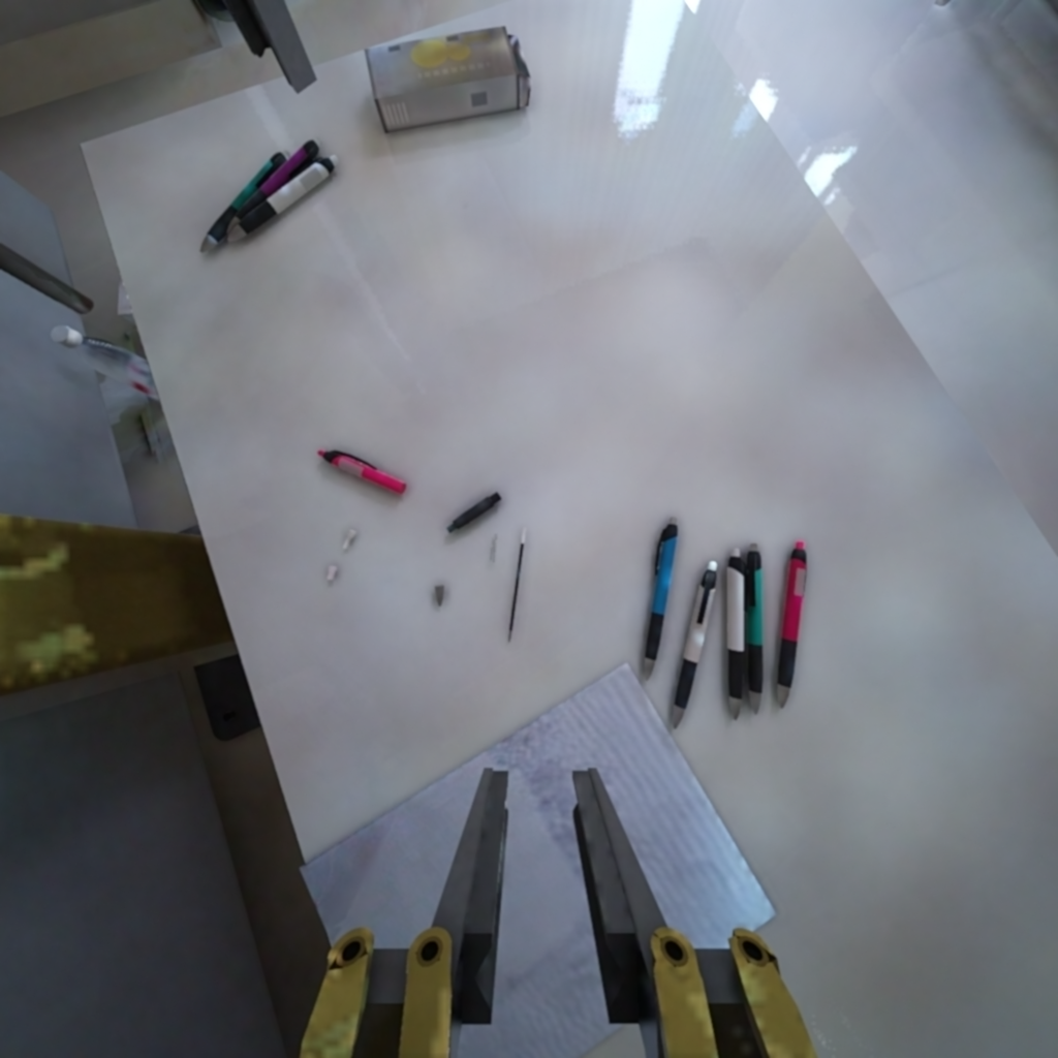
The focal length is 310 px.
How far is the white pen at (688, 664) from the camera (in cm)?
25.0
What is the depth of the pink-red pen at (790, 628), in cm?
25.5
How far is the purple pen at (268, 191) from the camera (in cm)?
32.4
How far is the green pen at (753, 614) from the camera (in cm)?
25.0
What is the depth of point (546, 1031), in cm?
22.7
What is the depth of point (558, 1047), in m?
0.226
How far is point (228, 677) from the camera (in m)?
0.637
